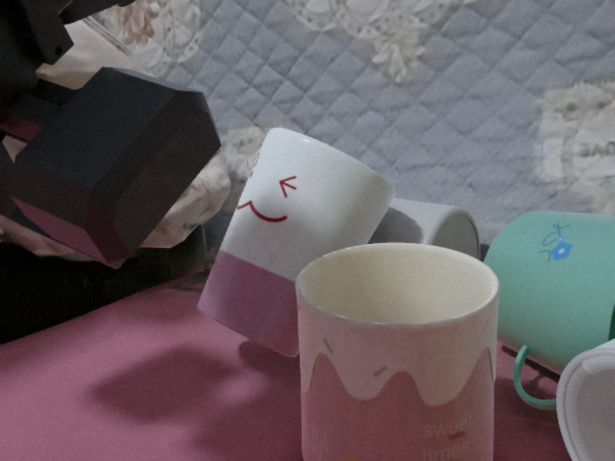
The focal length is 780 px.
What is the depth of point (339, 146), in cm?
61.2
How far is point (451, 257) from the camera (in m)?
0.343
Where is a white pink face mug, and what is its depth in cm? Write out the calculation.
Pixel: (282, 232)
Edge pixels: (245, 336), (338, 149)
Span in pixels = √((338 − 245)² + (336 − 149)²) = 209 px
True span ≈ 10.8 cm
Depth = focal length × true span ÷ span in pixels = 780 × 10.8 ÷ 209 = 40.3 cm
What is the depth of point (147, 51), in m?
0.742
